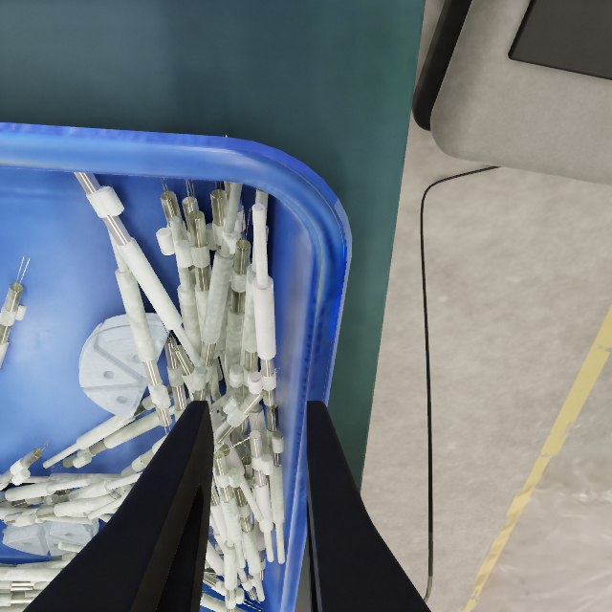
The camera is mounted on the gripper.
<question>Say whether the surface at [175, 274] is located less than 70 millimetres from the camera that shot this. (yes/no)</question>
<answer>No.</answer>
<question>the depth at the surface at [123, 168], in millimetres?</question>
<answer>112 millimetres.</answer>
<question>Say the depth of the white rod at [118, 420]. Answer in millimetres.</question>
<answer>204 millimetres.</answer>
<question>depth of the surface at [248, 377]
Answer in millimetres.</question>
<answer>162 millimetres.</answer>
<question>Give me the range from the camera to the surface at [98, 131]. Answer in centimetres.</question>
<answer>10.9 centimetres.</answer>
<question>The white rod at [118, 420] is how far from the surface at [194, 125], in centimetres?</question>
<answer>10.8 centimetres.</answer>
